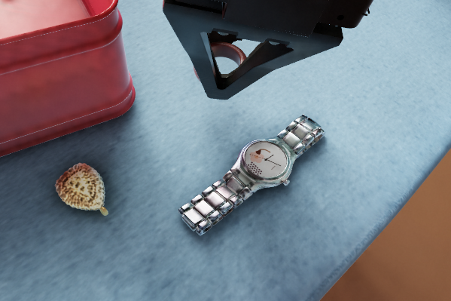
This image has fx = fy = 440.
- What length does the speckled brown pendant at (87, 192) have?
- 3.0 centimetres
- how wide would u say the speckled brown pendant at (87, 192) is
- 1.9 centimetres
